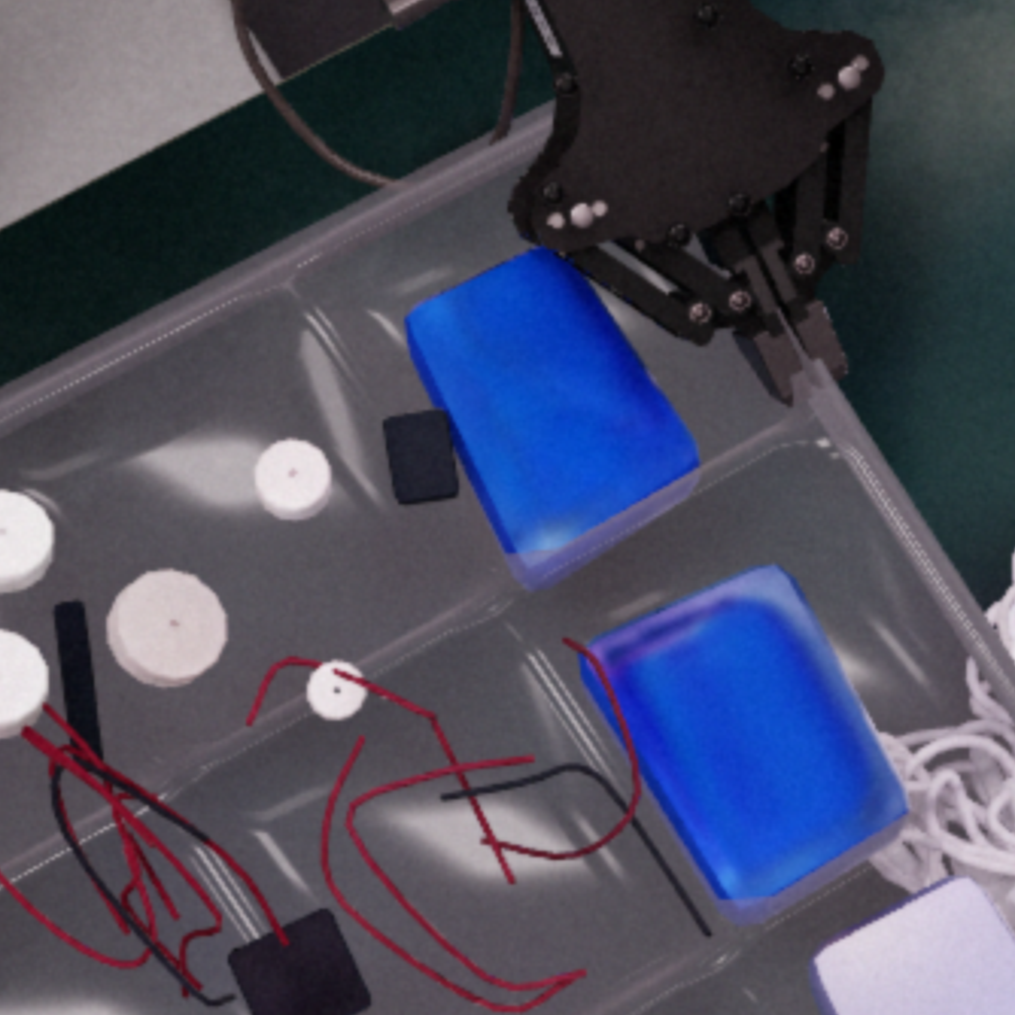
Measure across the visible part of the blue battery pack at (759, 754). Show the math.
True size ≈ 7.2 cm
Endpoints: (677, 599), (820, 867)
Apparent size = √((820 - 677)² + (867 - 599)²) = 304 px
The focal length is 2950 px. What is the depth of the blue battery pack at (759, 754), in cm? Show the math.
Distance = focal length × true size / apparent size = 2950 × 7.2 / 304 = 69.9 cm
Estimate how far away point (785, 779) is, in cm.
67.2
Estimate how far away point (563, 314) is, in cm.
70.4
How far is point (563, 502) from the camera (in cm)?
69.0
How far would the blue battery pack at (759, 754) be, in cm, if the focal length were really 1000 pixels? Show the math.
Distance = focal length × true size / apparent size = 1000 × 7.2 / 304 = 23.7 cm
